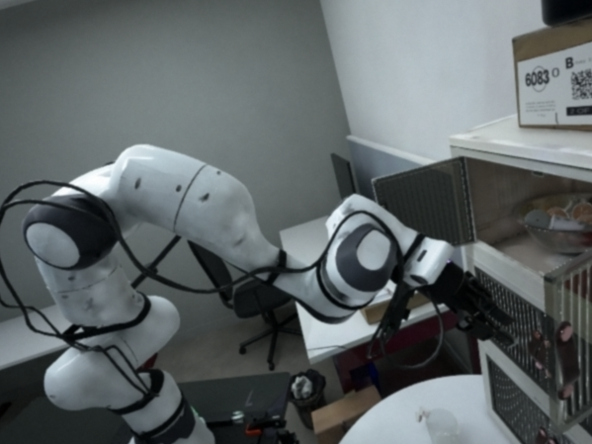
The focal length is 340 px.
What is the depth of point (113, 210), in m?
0.45
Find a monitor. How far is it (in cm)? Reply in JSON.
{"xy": [347, 186], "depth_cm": 238.7}
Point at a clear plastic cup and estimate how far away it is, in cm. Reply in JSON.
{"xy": [444, 418], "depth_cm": 96.4}
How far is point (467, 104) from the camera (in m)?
1.18
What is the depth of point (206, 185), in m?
0.45
